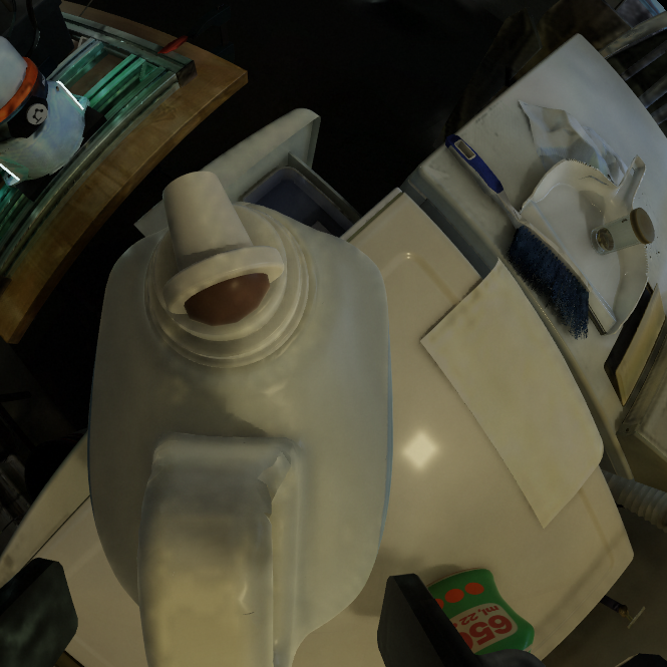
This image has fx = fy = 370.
**Estimate the camera's range to the point at column 520, row 325. A rough figure will do. Say it as you would aloud.**
Fourteen inches

**Give me the direct distance from the blue brush @ column 553, row 268 to the glass jar @ column 620, row 230. A rough figure will do. Say it as you would aloud.**
Six inches

**At what distance from the camera does the white sheet @ column 486, row 335 appear? A rough figure will do. Say it as you would aloud.**
Fourteen inches

**Compare the depth of the large white detergent jug @ column 187, row 420 and the glass jar @ column 620, row 230. Which is farther?**
The glass jar

